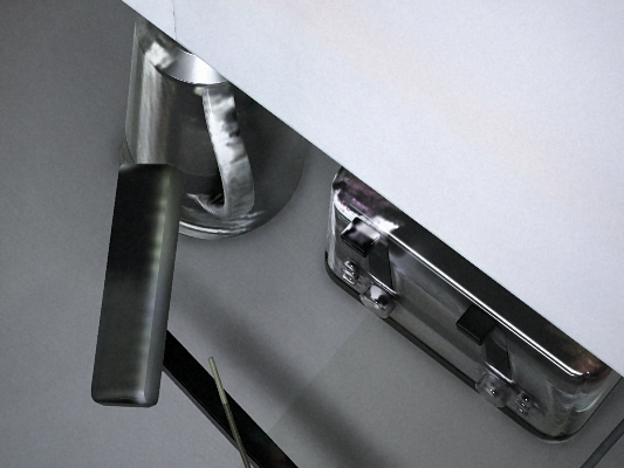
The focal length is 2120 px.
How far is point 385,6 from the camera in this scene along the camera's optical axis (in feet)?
3.679

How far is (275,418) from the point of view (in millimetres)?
1803

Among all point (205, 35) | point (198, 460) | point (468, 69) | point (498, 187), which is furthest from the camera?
point (198, 460)

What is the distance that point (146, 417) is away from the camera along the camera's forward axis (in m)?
1.800

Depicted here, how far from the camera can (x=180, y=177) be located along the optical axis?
1.515m

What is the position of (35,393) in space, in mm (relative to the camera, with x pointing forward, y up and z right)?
(1805, -136, -235)

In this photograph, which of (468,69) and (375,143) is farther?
(375,143)

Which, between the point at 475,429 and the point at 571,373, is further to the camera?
the point at 475,429

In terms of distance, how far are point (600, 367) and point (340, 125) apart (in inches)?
17.16

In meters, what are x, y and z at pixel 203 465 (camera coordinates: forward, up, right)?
(1.786, -0.195, -0.092)

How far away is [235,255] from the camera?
185.6 centimetres

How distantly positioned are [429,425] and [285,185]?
0.795ft

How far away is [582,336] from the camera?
1.296 metres

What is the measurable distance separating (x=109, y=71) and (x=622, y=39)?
3.271ft

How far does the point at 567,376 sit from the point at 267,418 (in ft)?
0.945

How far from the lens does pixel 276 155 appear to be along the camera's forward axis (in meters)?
1.788

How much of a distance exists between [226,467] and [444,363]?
205 mm

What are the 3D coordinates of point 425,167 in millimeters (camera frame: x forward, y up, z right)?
(1257, 39, 67)

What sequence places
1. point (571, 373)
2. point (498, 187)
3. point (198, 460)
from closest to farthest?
point (498, 187), point (571, 373), point (198, 460)

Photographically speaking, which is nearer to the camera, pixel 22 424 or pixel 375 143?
pixel 375 143

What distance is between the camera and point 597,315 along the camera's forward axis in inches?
49.34

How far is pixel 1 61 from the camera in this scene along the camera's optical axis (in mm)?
1918

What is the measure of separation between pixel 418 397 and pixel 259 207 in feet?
0.700
